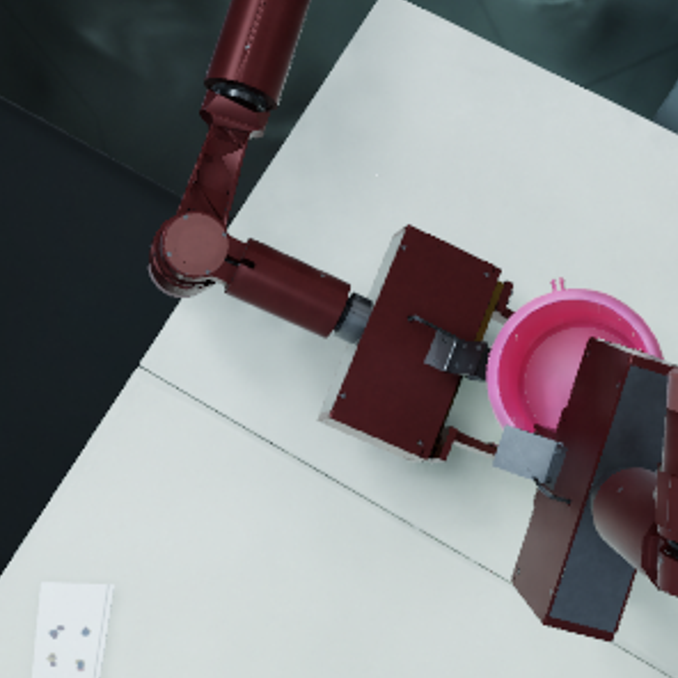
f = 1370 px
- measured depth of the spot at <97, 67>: 2.09 metres
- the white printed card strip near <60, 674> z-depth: 1.12 metres
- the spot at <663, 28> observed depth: 1.96 metres
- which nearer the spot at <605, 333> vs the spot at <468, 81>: the spot at <605, 333>
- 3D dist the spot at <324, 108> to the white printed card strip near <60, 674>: 0.53 metres
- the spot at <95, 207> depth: 1.52 metres
